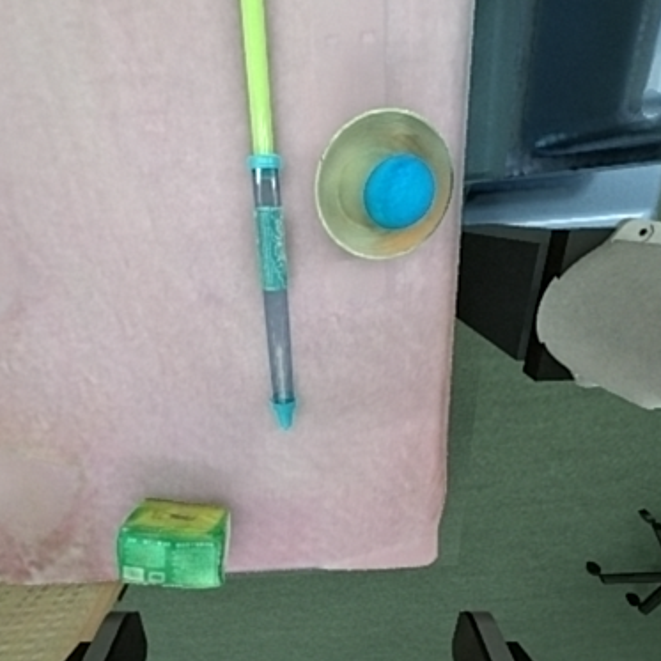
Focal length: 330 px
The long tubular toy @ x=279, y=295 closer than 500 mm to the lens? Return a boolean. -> True
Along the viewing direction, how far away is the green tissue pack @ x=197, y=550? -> 405 mm
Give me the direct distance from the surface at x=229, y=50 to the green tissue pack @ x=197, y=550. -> 546 mm
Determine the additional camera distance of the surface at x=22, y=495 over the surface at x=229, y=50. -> 143 mm
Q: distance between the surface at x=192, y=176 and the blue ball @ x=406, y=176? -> 203 mm
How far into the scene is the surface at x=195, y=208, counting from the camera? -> 320 mm
